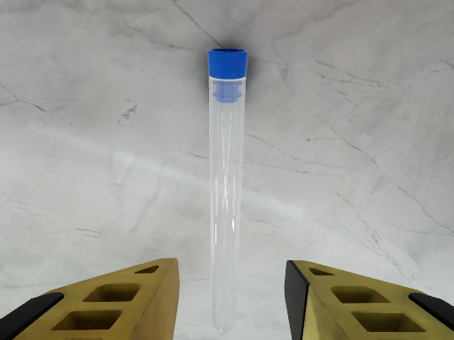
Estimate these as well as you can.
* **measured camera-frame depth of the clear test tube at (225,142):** 13 cm.
